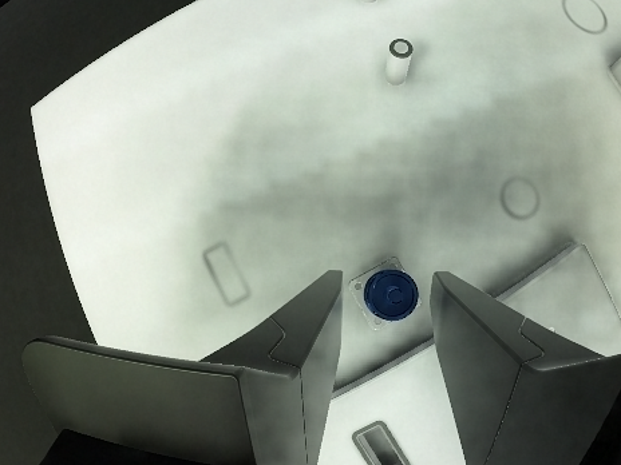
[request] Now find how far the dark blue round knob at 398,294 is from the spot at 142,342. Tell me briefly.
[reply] 0.091 m or so.
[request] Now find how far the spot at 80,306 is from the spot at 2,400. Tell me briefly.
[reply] 0.073 m or so.
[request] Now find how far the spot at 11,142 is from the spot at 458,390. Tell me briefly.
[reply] 0.208 m or so.
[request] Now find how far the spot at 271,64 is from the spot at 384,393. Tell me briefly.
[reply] 0.119 m or so.
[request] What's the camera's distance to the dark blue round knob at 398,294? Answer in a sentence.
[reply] That's 0.094 m.
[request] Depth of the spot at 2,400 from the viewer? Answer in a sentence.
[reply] The depth is 0.140 m.
